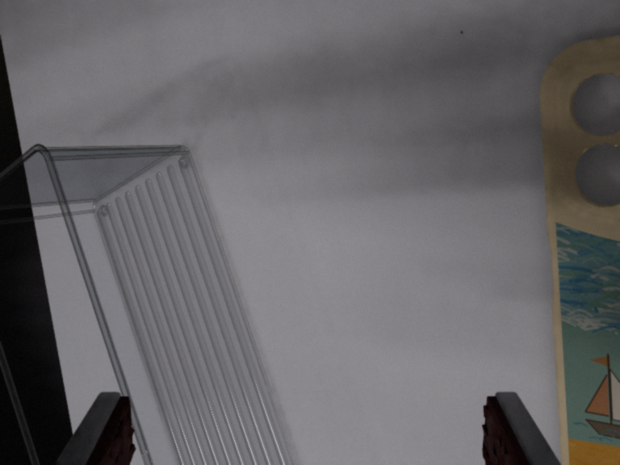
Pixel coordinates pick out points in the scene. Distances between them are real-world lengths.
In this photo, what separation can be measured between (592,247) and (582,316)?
2.2 centimetres

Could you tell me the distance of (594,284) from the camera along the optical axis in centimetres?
21.9

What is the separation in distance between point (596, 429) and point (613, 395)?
0.01 m

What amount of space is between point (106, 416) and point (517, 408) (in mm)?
95

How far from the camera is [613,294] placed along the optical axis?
0.709ft

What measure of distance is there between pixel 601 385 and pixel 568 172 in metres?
0.07

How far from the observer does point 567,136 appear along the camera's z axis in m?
0.22

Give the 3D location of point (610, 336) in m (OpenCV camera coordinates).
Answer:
(0.088, 0.031, 0.219)

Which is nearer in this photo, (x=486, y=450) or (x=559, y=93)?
(x=486, y=450)

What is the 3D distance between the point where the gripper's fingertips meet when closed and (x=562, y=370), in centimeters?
9.2

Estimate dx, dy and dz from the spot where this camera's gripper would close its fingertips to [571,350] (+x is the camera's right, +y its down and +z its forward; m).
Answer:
(0.081, -0.012, 0.043)

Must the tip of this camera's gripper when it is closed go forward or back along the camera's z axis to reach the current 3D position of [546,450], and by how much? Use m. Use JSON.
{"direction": "back", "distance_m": 0.027}

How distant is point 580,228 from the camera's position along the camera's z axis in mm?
219

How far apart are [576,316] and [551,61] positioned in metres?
0.08

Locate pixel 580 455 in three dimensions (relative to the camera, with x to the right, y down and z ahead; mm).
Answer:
(84, 70, 232)

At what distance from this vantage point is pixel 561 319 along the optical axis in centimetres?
22.8

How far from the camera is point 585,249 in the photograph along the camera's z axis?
21.9 cm

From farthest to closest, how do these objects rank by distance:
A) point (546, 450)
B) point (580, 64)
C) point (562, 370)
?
1. point (562, 370)
2. point (580, 64)
3. point (546, 450)

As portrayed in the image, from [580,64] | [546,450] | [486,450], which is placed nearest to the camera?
[546,450]

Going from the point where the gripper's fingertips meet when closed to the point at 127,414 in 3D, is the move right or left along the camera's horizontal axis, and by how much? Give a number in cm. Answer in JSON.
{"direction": "left", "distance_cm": 4.3}

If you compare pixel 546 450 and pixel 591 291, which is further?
pixel 591 291

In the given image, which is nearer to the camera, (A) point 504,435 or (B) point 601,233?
(A) point 504,435

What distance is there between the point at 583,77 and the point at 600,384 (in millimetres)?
91

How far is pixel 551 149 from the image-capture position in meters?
0.22

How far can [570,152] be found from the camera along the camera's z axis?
0.708 feet

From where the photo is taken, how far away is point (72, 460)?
0.505 feet

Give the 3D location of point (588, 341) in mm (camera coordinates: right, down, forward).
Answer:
(84, 33, 224)
